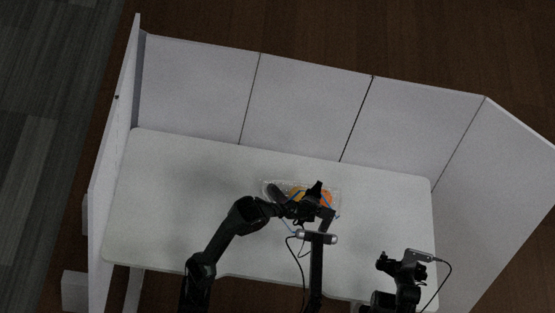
Give an estimate of the distance between the spot at pixel [370, 292] and the spot at pixel [460, 265].
a. 0.17 metres b. 0.08 metres c. 0.35 metres d. 0.73 metres
-> d
Does the spot at pixel [460, 265] lie farther from the camera than the spot at pixel [370, 292]?
a. No b. Yes
-> b
Depth of the spot at pixel [349, 151] from the viewer?
a. 3.05 metres b. 16.69 metres c. 9.47 metres d. 5.37 metres
-> a
From this vantage point, how far off is the spot at pixel [177, 118]?
a. 1.99 metres b. 4.43 metres c. 6.62 metres d. 2.97 metres
-> d
Estimate the real-world distance between the spot at pixel [511, 165] and the spot at pixel [177, 118].
a. 1.24 metres b. 2.65 metres
-> a
From where the camera sits, does the spot at pixel [484, 306] lie nearer than the spot at pixel [229, 274]?
a. No b. Yes
-> a
Camera distance of the spot at pixel [511, 165]?
a. 2.87 metres b. 4.89 metres
-> a
